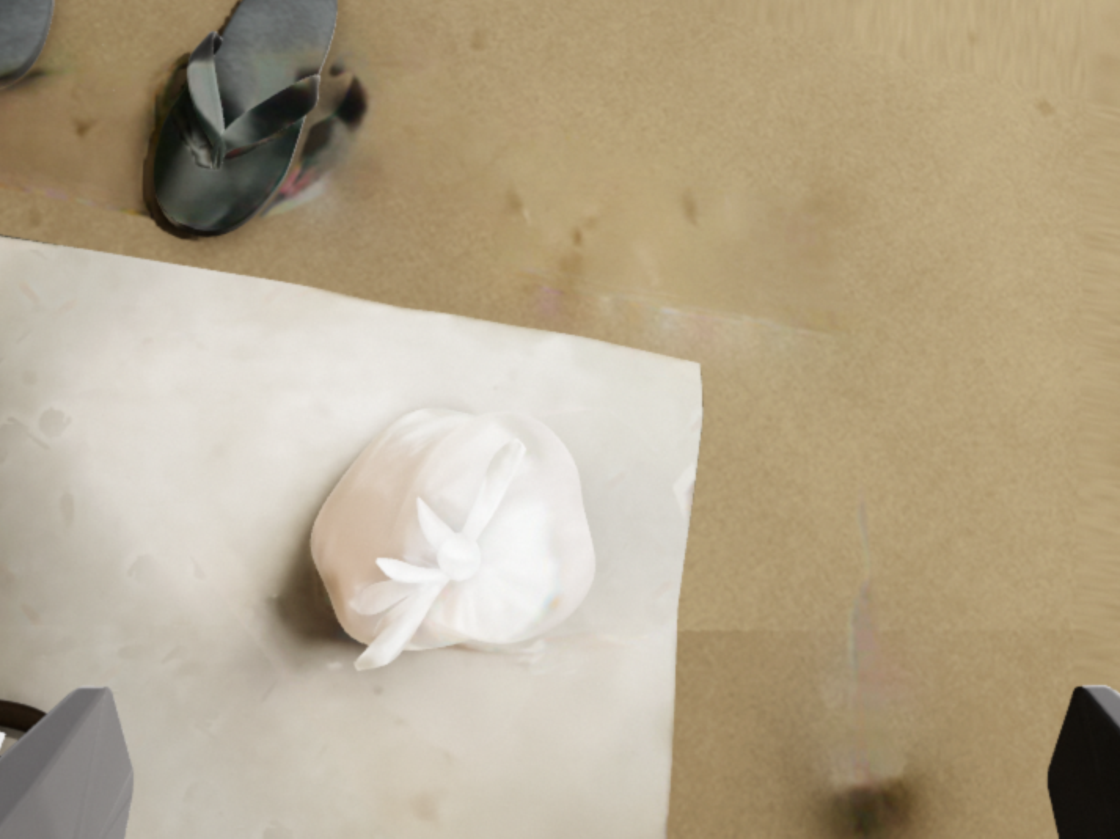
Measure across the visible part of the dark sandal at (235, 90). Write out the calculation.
True size ~ 10.3 cm
Endpoints: (187, 70), (304, 120)
Size in the image = sqrt((304 - 187)**2 + (120 - 70)**2) = 127 px
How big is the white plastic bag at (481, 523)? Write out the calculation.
True size ~ 17.7 cm
Endpoints: (312, 557), (582, 503)
Size in the image = sqrt((582 - 312)**2 + (557 - 503)**2) = 275 px
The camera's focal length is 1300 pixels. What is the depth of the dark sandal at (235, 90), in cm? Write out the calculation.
Distance = focal length * true size / size in the image = 1300 * 10.3 / 127 = 105.4 cm
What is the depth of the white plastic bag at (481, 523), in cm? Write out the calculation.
Distance = focal length * true size / size in the image = 1300 * 17.7 / 275 = 83.7 cm
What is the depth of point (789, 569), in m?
1.125
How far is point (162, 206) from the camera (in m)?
1.072
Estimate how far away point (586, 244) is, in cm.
116.1
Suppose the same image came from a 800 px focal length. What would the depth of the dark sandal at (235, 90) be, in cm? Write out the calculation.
Distance = focal length * true size / size in the image = 800 * 10.3 / 127 = 64.9 cm
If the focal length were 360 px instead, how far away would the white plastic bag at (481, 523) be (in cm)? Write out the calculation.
Distance = focal length * true size / size in the image = 360 * 17.7 / 275 = 23.2 cm
